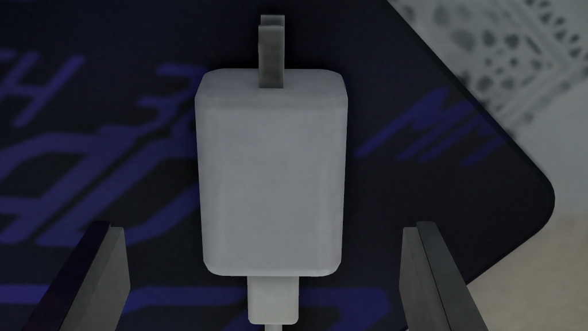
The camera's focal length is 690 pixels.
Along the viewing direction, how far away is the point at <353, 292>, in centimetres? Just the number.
22.7

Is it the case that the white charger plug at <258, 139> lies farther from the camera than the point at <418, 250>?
yes

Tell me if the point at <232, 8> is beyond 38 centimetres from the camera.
no

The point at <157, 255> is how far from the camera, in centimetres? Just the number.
22.1

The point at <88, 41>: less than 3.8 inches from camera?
no

